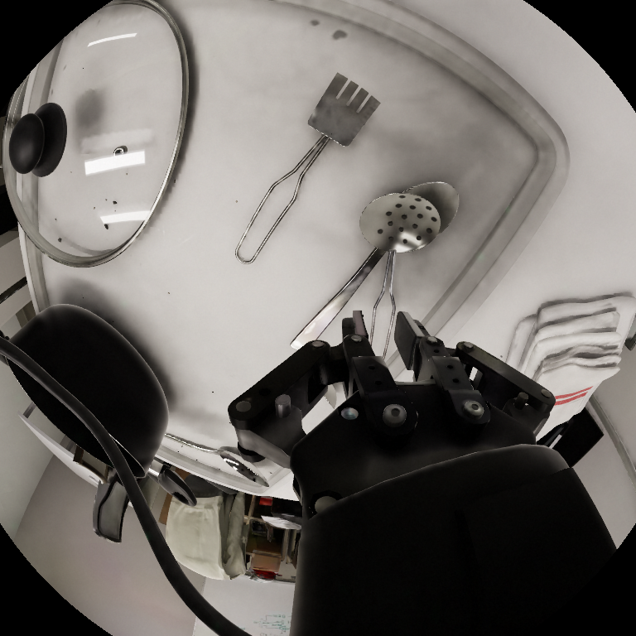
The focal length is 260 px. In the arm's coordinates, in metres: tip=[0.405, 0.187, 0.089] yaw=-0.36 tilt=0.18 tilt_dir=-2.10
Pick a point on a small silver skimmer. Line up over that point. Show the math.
Small silver skimmer: pixel (410, 232)
Where the gripper would land: (374, 304)
Gap right in the image ≈ 0.018 m
Gap up in the image ≈ 0.057 m
Image right, in the arm's axes = (cos(yaw), sin(yaw)) = (cos(-0.36), sin(-0.36)) = (0.936, -0.352)
Image up, in the arm's axes = (-sin(yaw), cos(yaw)) = (0.352, 0.936)
Move = gap right × image right + gap up × image up = 0.018 × (0.936, -0.352) + 0.057 × (0.352, 0.936) = (0.037, 0.047) m
New position = tip + move = (0.405, 0.187) + (0.037, 0.047) = (0.442, 0.234) m
Distance to move = √(0.037² + 0.047²) = 0.060 m
Lined up before the move (within 0.02 m)? 0.060 ≥ 0.02, so no
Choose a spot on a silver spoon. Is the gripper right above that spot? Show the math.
Silver spoon: pixel (310, 331)
Where the gripper would land: (374, 304)
Gap right in the image ≈ -0.048 m
Gap up in the image ≈ -0.028 m
Image right, in the arm's axes = (cos(yaw), sin(yaw)) = (cos(-0.36), sin(-0.36)) = (0.936, -0.352)
Image up, in the arm's axes = (-sin(yaw), cos(yaw)) = (0.352, 0.936)
Move = gap right × image right + gap up × image up = -0.048 × (0.936, -0.352) + (-0.028) × (0.352, 0.936) = (-0.055, -0.009) m
New position = tip + move = (0.405, 0.187) + (-0.055, -0.009) = (0.350, 0.178) m
Distance to move = √((-0.055)² + (-0.009)²) = 0.056 m
Lined up (within 0.02 m)? 0.056 ≥ 0.02, so no
